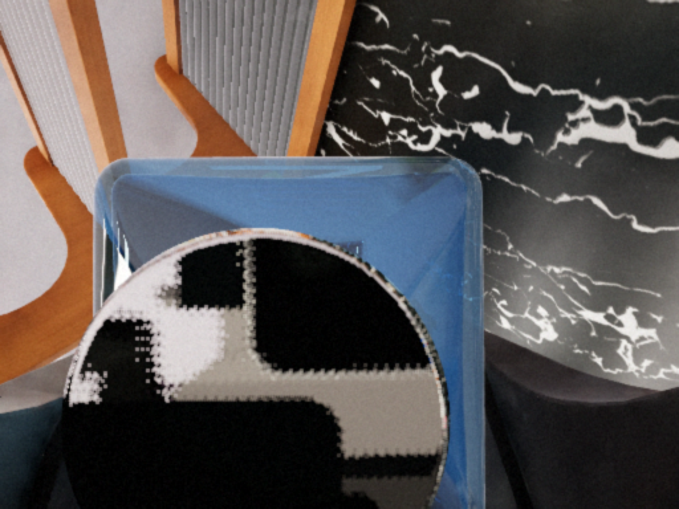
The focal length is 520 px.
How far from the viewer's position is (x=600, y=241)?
24.8 centimetres

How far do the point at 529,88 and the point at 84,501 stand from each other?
0.785 ft

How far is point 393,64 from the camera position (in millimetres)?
290

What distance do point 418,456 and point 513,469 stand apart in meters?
0.045

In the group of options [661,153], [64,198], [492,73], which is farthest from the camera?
[64,198]

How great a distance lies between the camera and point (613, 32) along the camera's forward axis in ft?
0.646

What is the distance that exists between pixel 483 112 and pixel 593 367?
0.511 feet

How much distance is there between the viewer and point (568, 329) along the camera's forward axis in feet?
0.958

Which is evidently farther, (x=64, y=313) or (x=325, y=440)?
(x=64, y=313)

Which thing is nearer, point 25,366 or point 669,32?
point 669,32

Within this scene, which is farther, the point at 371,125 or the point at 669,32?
the point at 371,125

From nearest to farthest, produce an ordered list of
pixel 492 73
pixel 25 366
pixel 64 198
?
pixel 492 73
pixel 25 366
pixel 64 198

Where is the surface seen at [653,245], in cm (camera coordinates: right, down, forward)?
(13.8, -0.4, 22.8)

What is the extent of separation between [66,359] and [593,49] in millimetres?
212

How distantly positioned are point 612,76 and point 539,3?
42mm

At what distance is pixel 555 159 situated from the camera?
0.243m

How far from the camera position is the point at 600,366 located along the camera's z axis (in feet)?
0.945

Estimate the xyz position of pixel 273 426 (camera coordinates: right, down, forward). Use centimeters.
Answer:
(-0.5, 1.4, 4.3)

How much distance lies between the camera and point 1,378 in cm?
31.5

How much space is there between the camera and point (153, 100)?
0.509m

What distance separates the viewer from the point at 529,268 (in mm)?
290

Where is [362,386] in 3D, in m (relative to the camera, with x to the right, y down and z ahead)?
(0.002, 0.011, 0.043)

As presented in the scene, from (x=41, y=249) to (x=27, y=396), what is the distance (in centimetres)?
48.6
